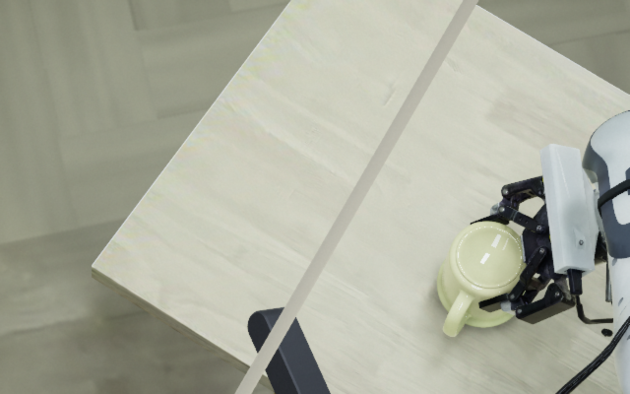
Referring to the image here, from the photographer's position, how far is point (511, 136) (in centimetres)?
279.8

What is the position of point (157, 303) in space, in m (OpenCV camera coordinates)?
(-0.167, 0.113, 2.679)

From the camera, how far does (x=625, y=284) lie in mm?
2218

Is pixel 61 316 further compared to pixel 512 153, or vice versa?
pixel 61 316

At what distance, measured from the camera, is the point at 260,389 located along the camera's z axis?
338.6cm

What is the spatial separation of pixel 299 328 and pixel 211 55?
4.881 feet

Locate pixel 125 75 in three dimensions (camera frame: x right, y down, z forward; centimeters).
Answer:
(-26.8, -17.2, 356.6)

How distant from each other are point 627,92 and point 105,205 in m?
0.767

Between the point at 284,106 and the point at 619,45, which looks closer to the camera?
the point at 284,106

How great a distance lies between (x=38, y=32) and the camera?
3582mm

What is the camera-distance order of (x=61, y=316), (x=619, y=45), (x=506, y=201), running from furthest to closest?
(x=619, y=45), (x=61, y=316), (x=506, y=201)

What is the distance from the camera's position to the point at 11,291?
3416 millimetres

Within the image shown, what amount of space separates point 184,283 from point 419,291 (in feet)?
0.828

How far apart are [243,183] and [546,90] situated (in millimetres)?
362

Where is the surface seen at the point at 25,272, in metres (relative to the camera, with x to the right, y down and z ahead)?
(-0.394, 0.102, 3.429)

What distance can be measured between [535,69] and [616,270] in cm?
63.4

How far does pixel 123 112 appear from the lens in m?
3.541

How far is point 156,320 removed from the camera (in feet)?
11.205

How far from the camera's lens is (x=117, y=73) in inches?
140.39

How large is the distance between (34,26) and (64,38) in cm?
4.6

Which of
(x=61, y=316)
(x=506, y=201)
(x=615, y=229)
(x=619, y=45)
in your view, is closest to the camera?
(x=615, y=229)

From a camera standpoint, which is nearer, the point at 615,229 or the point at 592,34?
the point at 615,229

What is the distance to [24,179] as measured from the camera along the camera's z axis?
11.437 ft
